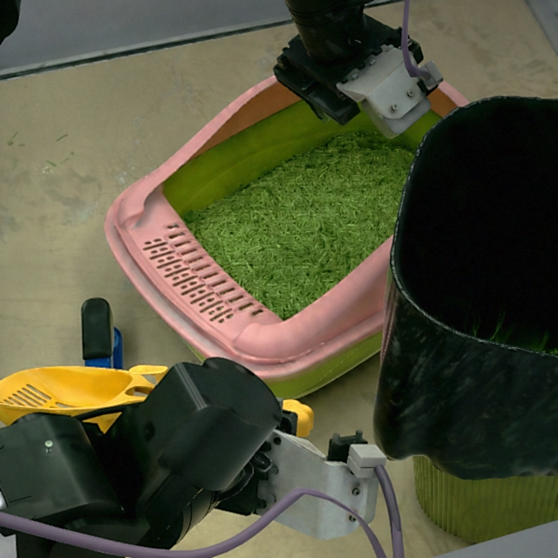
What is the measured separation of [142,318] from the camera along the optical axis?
1333 millimetres

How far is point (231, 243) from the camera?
53.41 inches

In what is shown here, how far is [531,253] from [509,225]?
0.095 ft

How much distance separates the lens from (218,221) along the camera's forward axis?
1.375 metres

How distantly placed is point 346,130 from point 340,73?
0.286 m

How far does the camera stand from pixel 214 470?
78.5cm

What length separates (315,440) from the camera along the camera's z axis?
1.233 m

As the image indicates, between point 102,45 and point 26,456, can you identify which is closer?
point 26,456

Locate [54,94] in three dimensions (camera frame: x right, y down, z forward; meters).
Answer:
(-0.251, -0.206, 1.548)

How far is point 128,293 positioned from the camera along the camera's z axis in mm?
1355

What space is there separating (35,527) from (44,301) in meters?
0.657

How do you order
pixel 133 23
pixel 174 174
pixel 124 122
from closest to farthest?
pixel 174 174
pixel 124 122
pixel 133 23

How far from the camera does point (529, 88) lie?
59.65 inches

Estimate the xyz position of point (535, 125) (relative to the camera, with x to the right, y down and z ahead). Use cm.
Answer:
(19.9, -11.9, 107.5)

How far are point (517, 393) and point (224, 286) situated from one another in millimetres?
389

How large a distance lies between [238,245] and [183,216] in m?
0.073

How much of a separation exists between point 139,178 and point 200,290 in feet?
0.865

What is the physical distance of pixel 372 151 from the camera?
4.678ft

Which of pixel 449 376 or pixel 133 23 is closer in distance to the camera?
pixel 449 376

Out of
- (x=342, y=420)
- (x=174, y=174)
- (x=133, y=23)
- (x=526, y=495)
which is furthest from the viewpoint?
(x=133, y=23)

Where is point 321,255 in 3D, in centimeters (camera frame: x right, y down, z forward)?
(4.1, -2.2, 134.0)

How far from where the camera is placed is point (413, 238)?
3.339ft
